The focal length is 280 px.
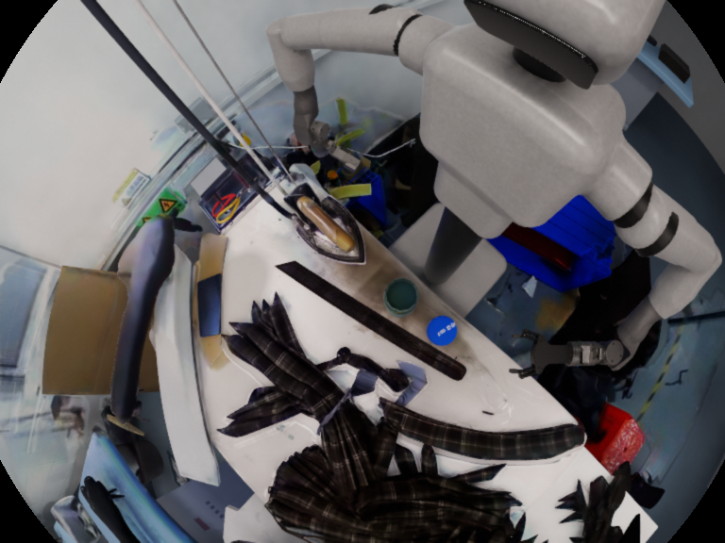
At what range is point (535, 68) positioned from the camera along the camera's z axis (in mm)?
198

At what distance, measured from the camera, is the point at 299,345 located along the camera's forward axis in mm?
698

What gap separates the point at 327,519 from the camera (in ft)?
1.635

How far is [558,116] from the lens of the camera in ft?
0.665

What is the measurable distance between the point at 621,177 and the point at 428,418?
24.44 inches

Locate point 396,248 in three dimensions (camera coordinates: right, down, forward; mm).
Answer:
(155, -107, 1292)

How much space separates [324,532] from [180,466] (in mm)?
466

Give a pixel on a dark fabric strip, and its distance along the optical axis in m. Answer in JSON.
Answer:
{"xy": [314, 284], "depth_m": 0.735}

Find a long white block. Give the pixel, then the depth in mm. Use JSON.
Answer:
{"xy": [179, 427], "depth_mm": 621}

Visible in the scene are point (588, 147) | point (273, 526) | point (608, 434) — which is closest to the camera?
point (588, 147)

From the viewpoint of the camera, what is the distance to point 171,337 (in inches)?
27.42

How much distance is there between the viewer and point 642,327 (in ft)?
1.238

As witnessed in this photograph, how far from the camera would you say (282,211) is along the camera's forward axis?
769 mm

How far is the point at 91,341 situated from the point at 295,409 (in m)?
0.931

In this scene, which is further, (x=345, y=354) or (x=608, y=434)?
(x=608, y=434)

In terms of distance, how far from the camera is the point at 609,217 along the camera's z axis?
250 mm

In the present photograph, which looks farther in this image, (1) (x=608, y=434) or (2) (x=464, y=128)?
(1) (x=608, y=434)

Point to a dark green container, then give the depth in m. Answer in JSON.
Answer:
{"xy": [401, 300], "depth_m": 0.579}

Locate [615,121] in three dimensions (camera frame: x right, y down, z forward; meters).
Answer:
(0.292, -0.173, 0.196)

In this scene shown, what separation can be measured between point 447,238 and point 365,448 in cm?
57.0
